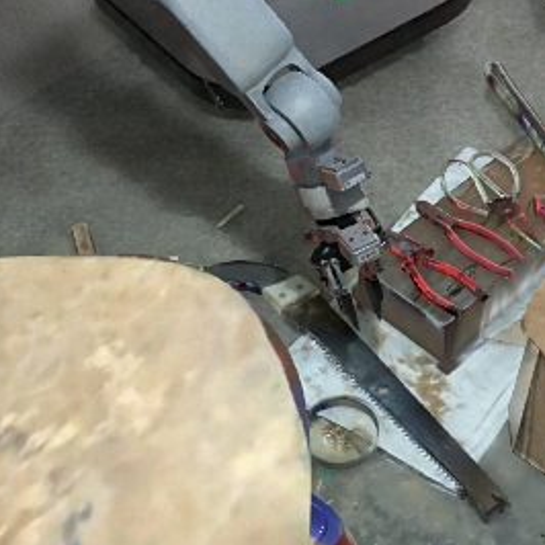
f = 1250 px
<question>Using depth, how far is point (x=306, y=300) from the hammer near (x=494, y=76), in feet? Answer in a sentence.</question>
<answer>In the real scene, point (x=306, y=300) and the hammer near (x=494, y=76) are separated by 1.6 feet, point to point.</answer>
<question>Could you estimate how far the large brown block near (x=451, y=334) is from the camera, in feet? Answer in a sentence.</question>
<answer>The camera is separated from the large brown block near (x=451, y=334) by 5.6 feet.</answer>
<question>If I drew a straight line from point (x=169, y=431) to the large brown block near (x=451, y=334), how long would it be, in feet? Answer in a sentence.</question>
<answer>The Euclidean distance from point (x=169, y=431) to the large brown block near (x=451, y=334) measures 2.5 feet.</answer>
